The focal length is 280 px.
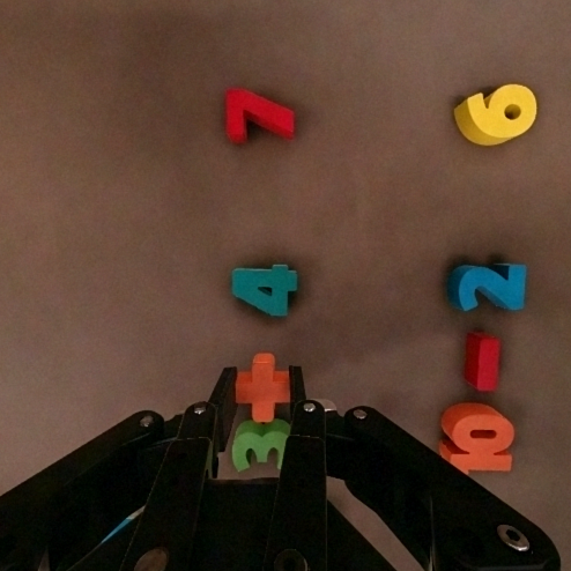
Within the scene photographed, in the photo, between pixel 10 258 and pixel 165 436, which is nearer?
pixel 165 436

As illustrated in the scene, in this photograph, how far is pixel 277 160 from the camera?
0.531ft

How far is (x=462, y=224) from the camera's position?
0.168 meters

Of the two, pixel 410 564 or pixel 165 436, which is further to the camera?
pixel 410 564

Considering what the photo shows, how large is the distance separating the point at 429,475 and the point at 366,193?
13.9 cm

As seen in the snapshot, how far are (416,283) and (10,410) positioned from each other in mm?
274

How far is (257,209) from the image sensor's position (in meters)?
0.166

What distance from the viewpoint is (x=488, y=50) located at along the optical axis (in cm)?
15.3

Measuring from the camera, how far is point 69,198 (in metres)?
0.165

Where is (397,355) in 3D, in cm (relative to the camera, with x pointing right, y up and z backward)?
(7.1, -4.3, -18.1)

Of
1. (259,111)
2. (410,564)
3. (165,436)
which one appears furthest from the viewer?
(410,564)

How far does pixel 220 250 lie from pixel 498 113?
17.4cm

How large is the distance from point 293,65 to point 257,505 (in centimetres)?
20.2

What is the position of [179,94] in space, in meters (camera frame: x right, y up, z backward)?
(-0.063, 0.114, -0.156)

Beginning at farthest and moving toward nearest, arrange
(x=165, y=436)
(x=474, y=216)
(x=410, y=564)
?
(x=410, y=564) → (x=474, y=216) → (x=165, y=436)

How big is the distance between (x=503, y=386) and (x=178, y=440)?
0.651 ft

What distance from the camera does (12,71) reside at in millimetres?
154

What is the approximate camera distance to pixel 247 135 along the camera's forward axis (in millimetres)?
160

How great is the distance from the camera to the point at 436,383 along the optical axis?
183 mm

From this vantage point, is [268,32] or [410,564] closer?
[268,32]

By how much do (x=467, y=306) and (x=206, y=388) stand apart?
167mm

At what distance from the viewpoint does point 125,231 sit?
168 millimetres

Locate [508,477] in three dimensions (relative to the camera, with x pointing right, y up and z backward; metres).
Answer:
(0.147, -0.125, -0.194)
